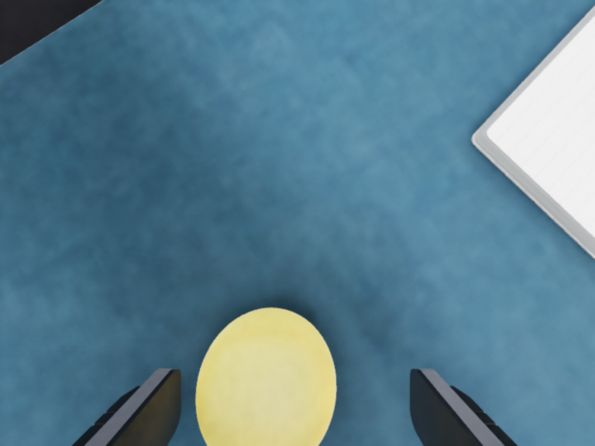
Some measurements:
Q: How far does the camera sit from the point at (455, 304)?
A: Somewhere near 11.3 centimeters.
Q: How far does the camera sit from the point at (355, 64)?
A: Somewhere near 11.7 centimeters.
Q: How far does the camera sit from the point at (484, 225)?
A: Somewhere near 11.4 centimeters.
